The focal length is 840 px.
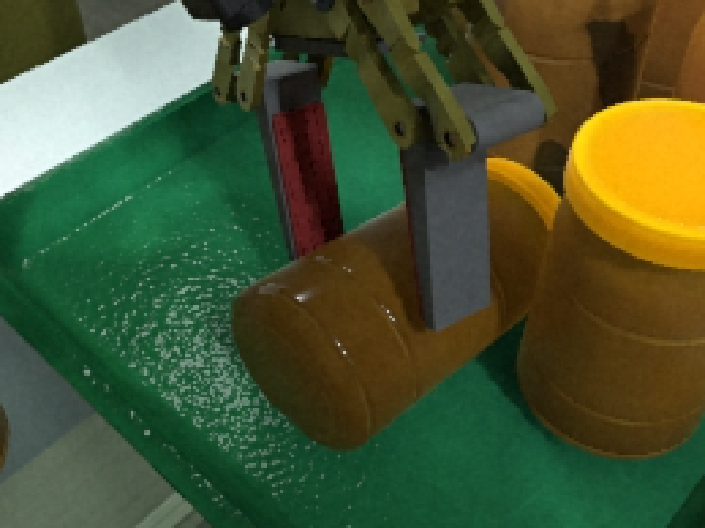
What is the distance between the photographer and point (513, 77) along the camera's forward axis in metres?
0.224

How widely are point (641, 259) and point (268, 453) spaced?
14.2 cm

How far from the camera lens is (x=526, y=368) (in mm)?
289

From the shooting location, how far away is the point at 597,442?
0.909 feet

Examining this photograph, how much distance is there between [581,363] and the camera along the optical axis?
0.255 metres

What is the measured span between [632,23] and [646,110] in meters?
0.077

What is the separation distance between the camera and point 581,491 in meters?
0.281

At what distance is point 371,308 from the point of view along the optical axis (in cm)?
26.3

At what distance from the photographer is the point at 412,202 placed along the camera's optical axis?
0.238m

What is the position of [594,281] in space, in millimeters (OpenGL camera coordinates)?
(66, -4, -231)

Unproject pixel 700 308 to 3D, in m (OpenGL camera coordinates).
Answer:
(0.091, -0.011, -0.223)

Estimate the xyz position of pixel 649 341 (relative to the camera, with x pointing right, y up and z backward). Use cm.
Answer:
(8.1, -2.1, -23.5)

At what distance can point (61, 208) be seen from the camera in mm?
365

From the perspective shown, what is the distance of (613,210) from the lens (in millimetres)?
211
